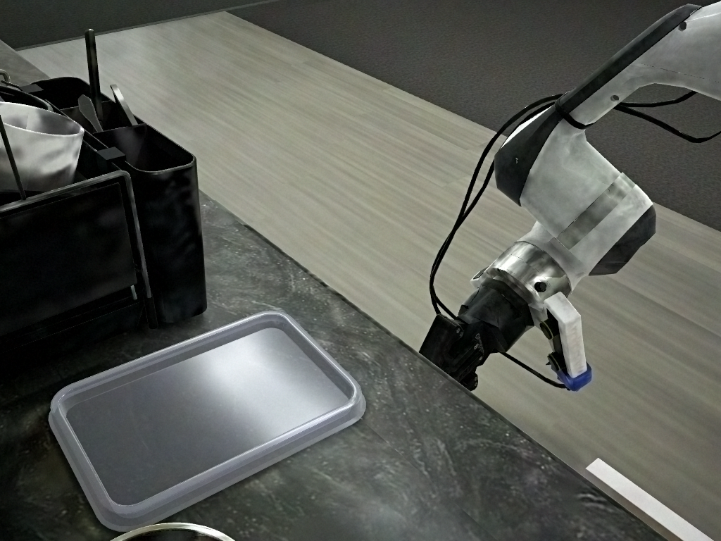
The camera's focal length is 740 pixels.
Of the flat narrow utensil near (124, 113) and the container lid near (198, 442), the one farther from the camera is the flat narrow utensil.
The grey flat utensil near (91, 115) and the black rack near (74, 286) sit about 7.2 inches from each other.
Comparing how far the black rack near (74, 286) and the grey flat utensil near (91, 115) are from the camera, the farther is the grey flat utensil.
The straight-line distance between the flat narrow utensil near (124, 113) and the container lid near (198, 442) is 11.9 inches.
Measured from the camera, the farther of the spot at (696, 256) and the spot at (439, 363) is the spot at (696, 256).
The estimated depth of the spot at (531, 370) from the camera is 36.7 inches.
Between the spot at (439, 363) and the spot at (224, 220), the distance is 11.5 inches.
